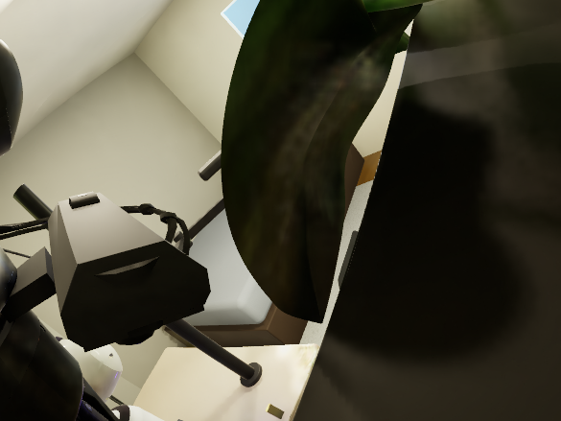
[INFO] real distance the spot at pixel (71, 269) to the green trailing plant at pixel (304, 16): 8.4 centimeters
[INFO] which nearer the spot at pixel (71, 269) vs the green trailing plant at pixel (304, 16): the green trailing plant at pixel (304, 16)
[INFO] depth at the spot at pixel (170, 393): 95.6 centimeters
